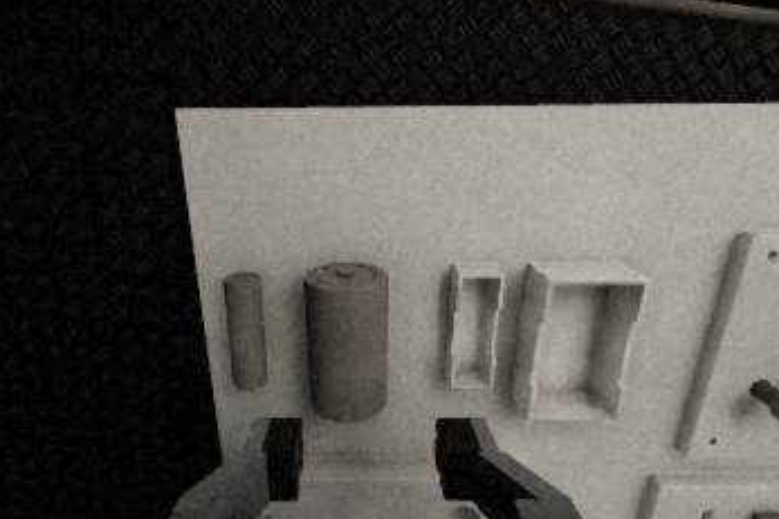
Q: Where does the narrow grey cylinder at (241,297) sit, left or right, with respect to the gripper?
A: Left.
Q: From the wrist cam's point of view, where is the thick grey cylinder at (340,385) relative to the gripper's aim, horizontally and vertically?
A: Left by 0.4 inches and up by 0.0 inches.
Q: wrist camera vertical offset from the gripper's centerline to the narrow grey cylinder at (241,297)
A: Up by 1.2 inches.
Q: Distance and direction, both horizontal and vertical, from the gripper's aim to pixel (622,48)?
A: Right by 3.8 inches and up by 4.9 inches.
